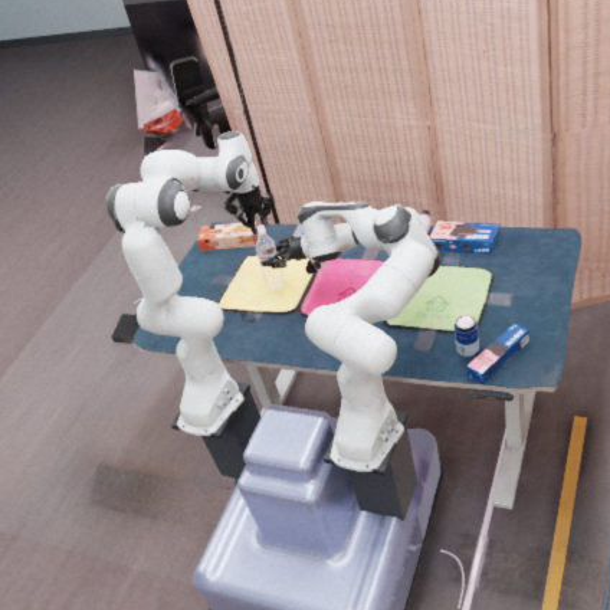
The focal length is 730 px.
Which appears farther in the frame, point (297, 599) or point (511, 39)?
point (511, 39)

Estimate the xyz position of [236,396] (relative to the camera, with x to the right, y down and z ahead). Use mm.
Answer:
(-205, 275, 2158)

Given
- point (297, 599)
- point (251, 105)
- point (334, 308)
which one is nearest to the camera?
point (334, 308)

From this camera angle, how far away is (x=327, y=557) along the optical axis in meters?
2.089

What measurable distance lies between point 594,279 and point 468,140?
78.3 cm

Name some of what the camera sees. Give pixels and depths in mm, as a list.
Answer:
- blue drink can (471, 346): 2070 mm

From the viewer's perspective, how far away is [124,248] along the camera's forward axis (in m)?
1.773

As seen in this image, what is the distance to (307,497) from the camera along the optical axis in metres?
1.921

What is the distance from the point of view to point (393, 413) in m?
1.913

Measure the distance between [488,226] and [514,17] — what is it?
647 millimetres

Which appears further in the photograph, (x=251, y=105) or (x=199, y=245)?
(x=251, y=105)

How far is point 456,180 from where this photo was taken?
297.4cm

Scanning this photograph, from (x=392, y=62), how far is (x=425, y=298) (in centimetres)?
99.4

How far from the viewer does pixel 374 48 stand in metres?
2.783

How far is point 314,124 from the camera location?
3.166m

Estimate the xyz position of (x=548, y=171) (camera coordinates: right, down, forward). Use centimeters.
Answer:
(86.6, -46.9, 266.9)

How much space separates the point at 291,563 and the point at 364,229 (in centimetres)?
100.1

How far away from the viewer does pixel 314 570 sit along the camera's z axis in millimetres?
2086
